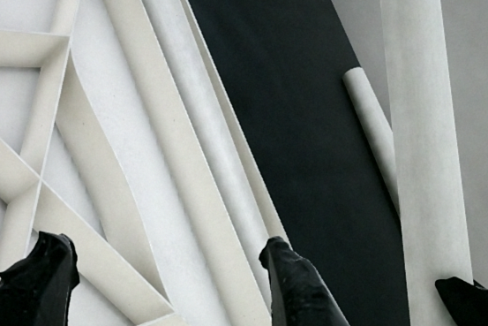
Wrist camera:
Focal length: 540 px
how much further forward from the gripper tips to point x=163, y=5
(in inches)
12.0

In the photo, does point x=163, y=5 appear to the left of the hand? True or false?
true

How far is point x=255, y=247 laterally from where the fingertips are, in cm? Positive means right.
4.0

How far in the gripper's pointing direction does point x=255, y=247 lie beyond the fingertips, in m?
0.171

